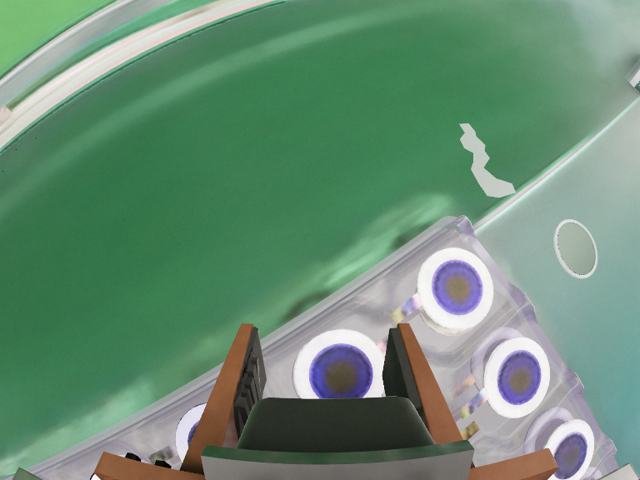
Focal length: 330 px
How far does the rail seen at (218, 12) lie from the point of view of this shot (cm)? Roughly is fine. Just the number. -> 27
Quick one: pixel (483, 299) nearer the lens than pixel (394, 354)? -> No.
What distance is the white-rimmed disc seen at (526, 365) from the camera at (cm)? Roughly is fine. Just the number. -> 14
Tell me how far into the scene the clear plastic pocket tray seen at (387, 291) sits, measured from the camera. I need it in cm. Roughly is fine. Just the number. -> 15
depth from camera for pixel (422, 396)
I need it in cm. Roughly is fine. Just the number. -> 8
How far back from the lens is pixel (545, 316) (cm)? Roughly is fine. Just the number. -> 18
How far does pixel (283, 56) lie from the point of view of this shot (cm)? Roughly is fine. Just the number. -> 26
Distance of pixel (402, 136) from the lens (cm)? Roughly is fine. Just the number. -> 23
